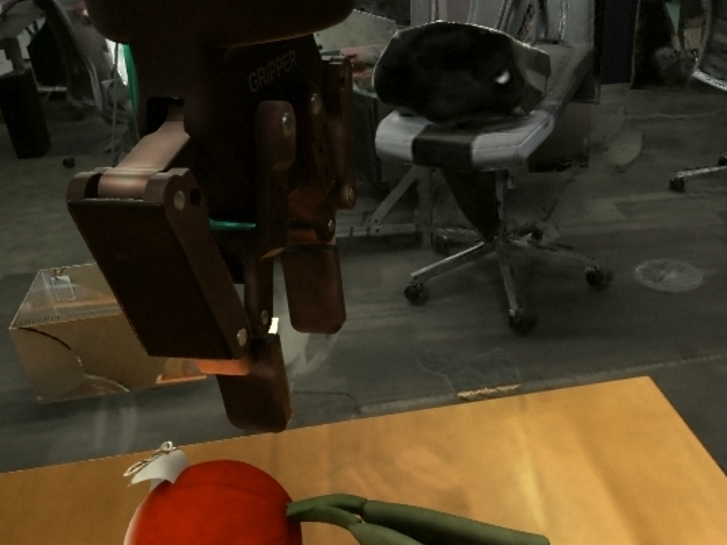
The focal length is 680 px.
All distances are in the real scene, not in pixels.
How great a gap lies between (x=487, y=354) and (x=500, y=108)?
738 mm

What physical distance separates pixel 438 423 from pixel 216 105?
306 millimetres

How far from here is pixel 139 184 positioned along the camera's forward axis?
15.6 centimetres

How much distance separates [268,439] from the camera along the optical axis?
438mm

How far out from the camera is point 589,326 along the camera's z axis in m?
2.055

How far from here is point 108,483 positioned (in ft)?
1.376

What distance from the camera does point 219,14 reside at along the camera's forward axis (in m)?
0.164

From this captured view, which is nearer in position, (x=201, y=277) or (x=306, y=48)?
(x=201, y=277)

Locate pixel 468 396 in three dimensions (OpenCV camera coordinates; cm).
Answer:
(28.1, 33.1, 180.8)

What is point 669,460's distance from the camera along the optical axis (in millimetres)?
384

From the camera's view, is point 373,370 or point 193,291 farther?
point 373,370

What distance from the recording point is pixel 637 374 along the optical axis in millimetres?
1830

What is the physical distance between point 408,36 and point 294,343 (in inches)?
39.71

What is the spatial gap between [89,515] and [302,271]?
23.1cm

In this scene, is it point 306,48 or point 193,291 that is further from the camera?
point 306,48

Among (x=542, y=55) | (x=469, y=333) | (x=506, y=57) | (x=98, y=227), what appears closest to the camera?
(x=98, y=227)

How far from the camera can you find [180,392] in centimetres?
197.8

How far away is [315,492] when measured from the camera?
39.4 centimetres

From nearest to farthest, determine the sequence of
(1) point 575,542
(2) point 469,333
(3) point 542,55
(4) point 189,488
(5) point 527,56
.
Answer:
1. (4) point 189,488
2. (1) point 575,542
3. (5) point 527,56
4. (3) point 542,55
5. (2) point 469,333

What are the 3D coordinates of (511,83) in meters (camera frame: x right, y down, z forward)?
(0.347, -0.442, 1.571)

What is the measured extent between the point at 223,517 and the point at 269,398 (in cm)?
9.3

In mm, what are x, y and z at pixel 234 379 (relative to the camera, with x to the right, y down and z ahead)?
(-41, 35, 224)

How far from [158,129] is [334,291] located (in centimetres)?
10.9
